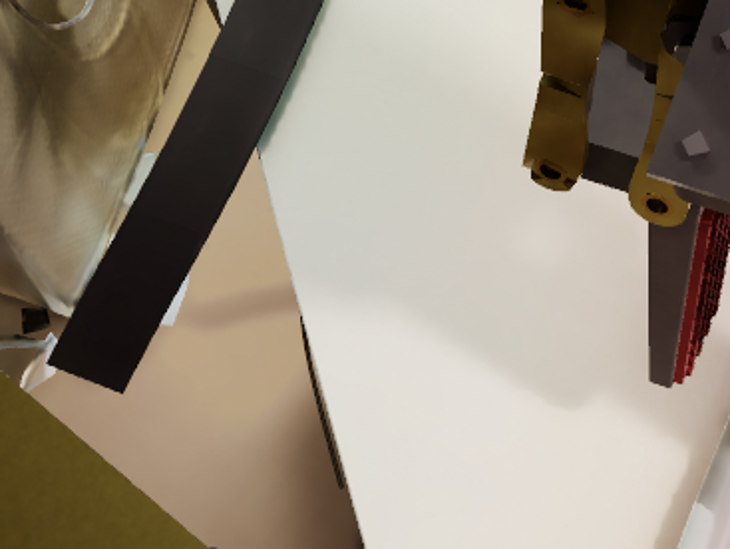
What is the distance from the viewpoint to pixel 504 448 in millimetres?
433

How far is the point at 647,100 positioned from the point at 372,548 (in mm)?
128

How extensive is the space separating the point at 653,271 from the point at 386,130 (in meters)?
0.107

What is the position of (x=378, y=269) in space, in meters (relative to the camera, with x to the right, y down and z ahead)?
(0.003, -0.001, 0.450)

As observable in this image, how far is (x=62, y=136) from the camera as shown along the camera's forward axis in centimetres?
119.1

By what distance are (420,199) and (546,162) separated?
0.347 feet

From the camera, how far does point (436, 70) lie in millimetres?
463

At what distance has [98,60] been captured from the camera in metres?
1.209

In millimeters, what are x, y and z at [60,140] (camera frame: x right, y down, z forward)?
(-178, -78, 1190)

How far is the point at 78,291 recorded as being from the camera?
4.191 ft

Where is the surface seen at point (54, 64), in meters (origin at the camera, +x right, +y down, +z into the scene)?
(-0.175, -0.119, 1.153)

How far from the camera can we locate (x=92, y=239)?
1.274 metres

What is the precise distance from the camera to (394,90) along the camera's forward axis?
463 mm

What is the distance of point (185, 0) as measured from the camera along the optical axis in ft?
4.333

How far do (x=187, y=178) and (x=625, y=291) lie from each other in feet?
0.339

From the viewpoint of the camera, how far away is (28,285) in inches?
49.29
